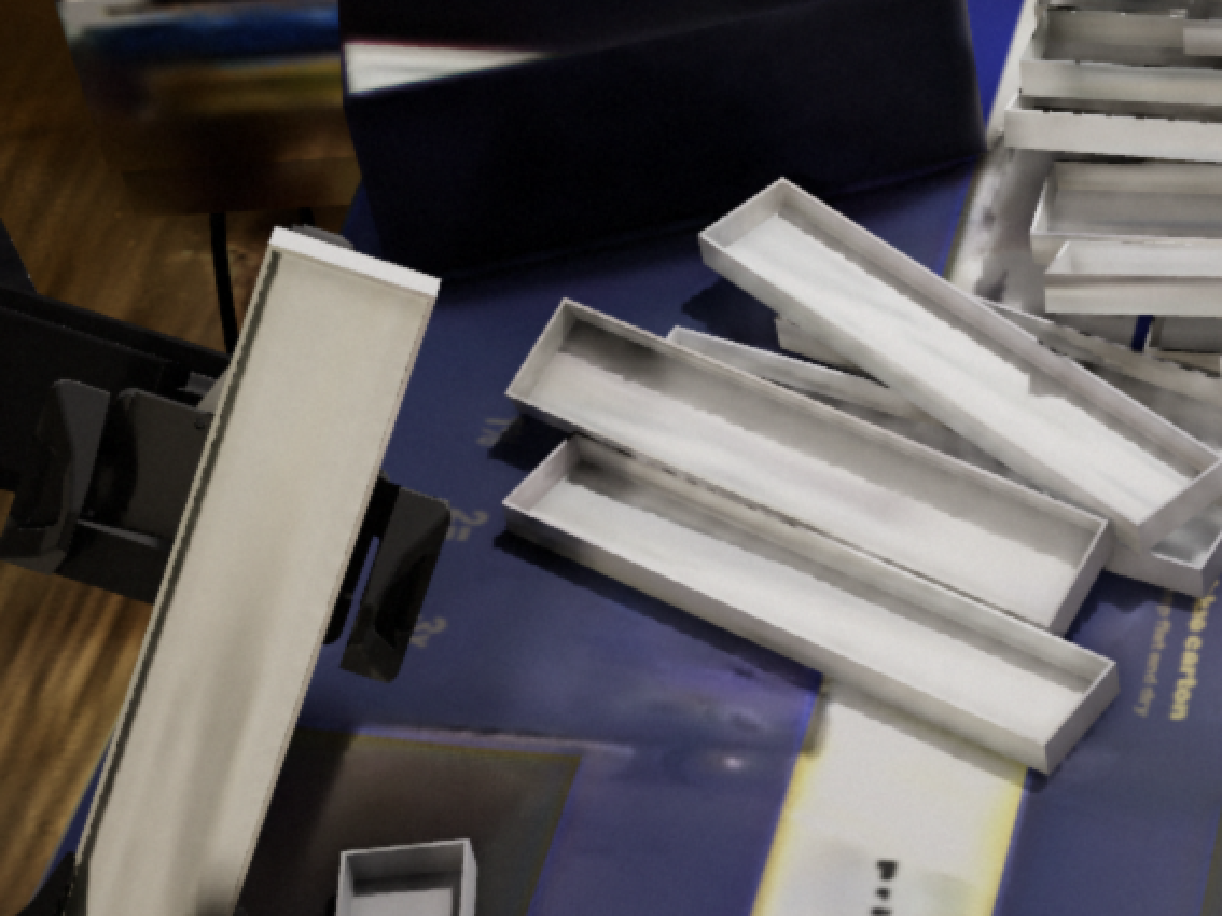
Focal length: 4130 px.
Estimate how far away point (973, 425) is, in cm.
185.4
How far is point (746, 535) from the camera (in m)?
1.86
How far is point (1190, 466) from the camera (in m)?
1.83
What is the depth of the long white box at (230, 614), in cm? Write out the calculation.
Actual size ≈ 5.4 cm
Endpoints: (159, 591), (320, 644)
Apparent size = √((320 − 159)² + (644 − 591)²) = 169 px
Depth = focal length × actual size ÷ apparent size = 4130 × 5.4 ÷ 169 = 132.0 cm
